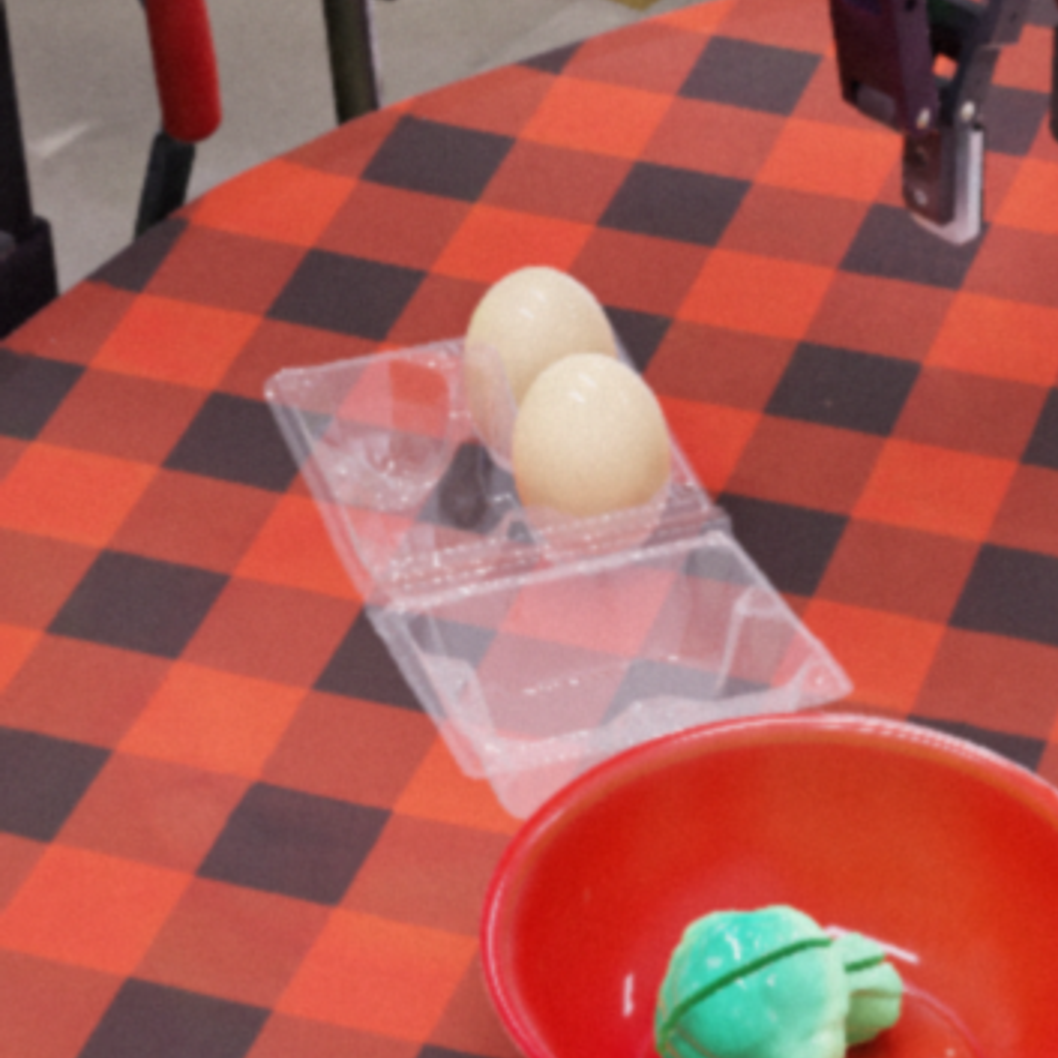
[request] the egg @ column 621, row 436 how wide
(Unit: meters)
[reply] 0.04m
[request] What's the distance from my viewpoint to the green toy vegetable @ column 813, row 999 in meters?
[reply] 1.16m
